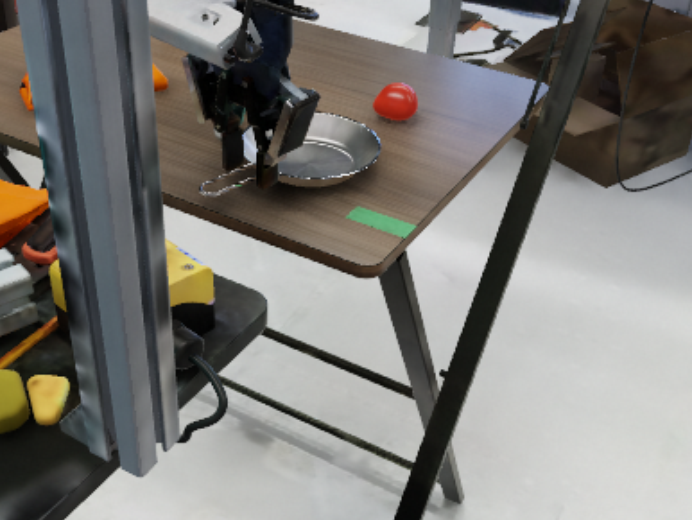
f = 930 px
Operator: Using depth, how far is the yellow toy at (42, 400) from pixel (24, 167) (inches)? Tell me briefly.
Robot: roughly 73.0 in
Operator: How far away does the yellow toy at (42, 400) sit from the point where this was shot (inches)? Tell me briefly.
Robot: Approximately 21.7 in.
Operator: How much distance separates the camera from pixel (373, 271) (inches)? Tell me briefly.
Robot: 30.9 in from the camera.
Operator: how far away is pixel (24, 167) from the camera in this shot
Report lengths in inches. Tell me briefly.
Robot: Looks like 89.5 in.
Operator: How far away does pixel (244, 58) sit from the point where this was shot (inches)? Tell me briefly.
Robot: 25.2 in or so.
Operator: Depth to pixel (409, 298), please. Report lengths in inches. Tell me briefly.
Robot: 35.4 in or so.
